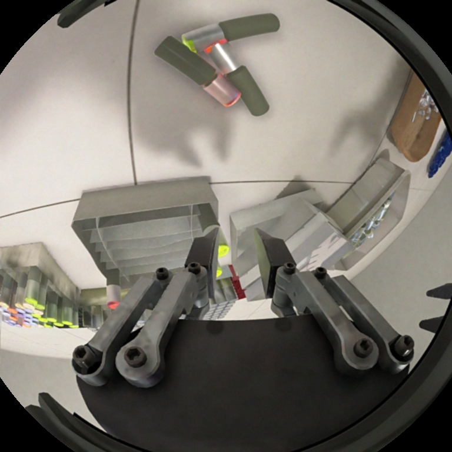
- fingertips → the vial at 240,81 (cm): 12
- nearest to gripper (the point at 110,236 | the point at 97,255): point at 110,236
- left-right and up-down from the gripper's centerline to the point at 204,183 (cm): left: 3, up: 2
